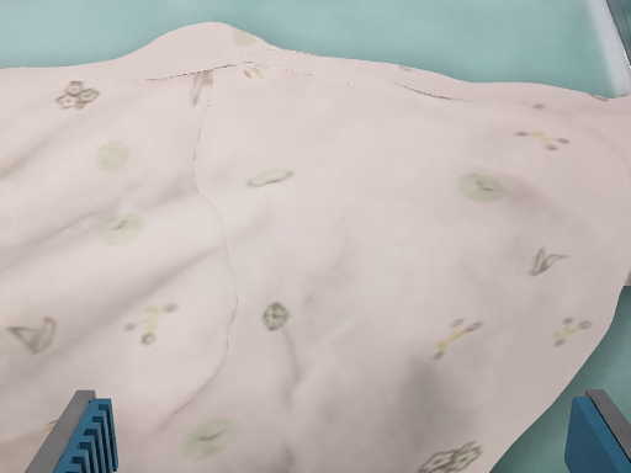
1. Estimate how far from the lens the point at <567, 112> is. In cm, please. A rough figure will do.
Its depth is about 25 cm.
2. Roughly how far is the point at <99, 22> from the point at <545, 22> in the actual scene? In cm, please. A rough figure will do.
About 18 cm, straight-line.
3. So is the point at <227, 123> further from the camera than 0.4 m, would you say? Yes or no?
no
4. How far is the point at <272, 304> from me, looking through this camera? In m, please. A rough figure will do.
Maybe 0.21 m.
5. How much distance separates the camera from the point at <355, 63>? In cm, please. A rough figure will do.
The point at <355, 63> sits about 26 cm away.
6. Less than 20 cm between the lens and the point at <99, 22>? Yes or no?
no
